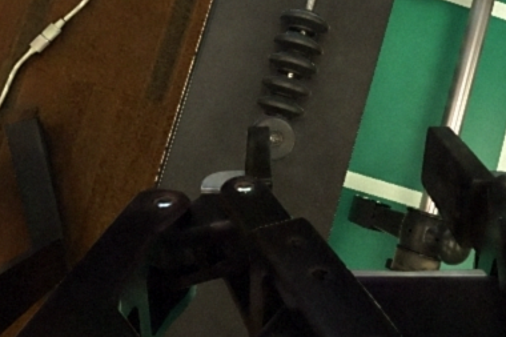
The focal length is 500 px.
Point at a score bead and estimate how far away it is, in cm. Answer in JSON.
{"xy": [294, 17], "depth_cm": 29.9}
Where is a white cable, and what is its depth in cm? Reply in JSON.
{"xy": [49, 31], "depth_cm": 112.9}
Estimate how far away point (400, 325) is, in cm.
8.4
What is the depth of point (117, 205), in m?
1.134
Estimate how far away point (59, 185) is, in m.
1.126
